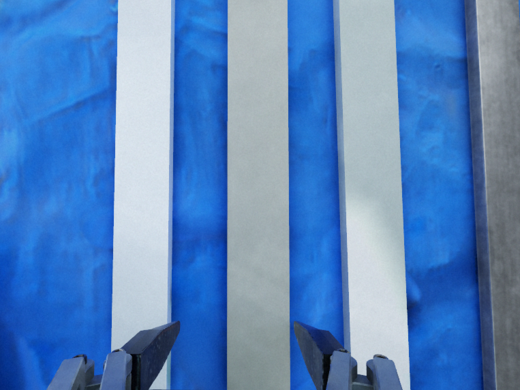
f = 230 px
- approach-axis distance from the gripper tips to the long metal strip near <264, 210>: 2.5 cm
- approach-axis distance from the gripper tips to the pale metal bar near <370, 275>: 2.7 cm
- approach-axis distance from the gripper tips to the long grey metal bar near <504, 280>: 3.0 cm
- approach-axis distance from the gripper tips to the point at <352, 211>: 2.6 cm
- approach-axis distance from the gripper tips to the point at <380, 102>: 2.7 cm
- approach-axis distance from the gripper tips to the point at <260, 320>: 2.5 cm
